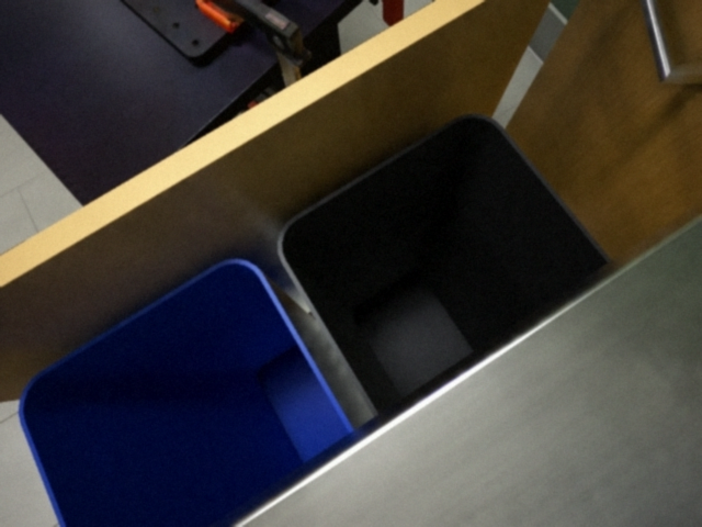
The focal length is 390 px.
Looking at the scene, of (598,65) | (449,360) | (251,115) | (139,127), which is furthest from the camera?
(449,360)

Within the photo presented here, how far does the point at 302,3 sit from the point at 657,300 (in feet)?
1.118

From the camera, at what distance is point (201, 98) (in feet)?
1.057

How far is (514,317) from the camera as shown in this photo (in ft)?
1.777

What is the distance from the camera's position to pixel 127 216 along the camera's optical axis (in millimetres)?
239

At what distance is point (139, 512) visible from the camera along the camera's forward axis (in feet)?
1.200

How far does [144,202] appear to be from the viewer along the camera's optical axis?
236 mm

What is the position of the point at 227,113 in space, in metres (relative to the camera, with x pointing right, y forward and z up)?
(-0.103, 0.325, 0.125)

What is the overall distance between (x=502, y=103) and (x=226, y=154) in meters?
1.114

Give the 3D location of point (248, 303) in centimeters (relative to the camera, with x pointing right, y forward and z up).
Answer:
(-11.9, 45.3, -4.7)

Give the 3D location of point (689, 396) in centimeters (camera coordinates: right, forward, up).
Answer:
(13.7, 15.8, -5.4)

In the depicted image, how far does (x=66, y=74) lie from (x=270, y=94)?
0.172 metres

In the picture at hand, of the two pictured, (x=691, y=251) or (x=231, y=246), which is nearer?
(x=691, y=251)

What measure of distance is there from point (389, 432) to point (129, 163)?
28.8 centimetres

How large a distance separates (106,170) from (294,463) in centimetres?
65.6

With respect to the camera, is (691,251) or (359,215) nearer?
(691,251)

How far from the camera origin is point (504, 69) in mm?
356

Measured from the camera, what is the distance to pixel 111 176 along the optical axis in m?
0.312

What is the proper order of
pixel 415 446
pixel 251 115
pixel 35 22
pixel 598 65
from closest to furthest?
pixel 415 446 < pixel 251 115 < pixel 35 22 < pixel 598 65

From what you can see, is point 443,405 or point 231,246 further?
point 231,246

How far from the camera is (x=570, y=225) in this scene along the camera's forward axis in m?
0.329

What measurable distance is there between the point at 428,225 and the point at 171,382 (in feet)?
1.407

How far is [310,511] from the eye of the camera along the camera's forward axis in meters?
0.157
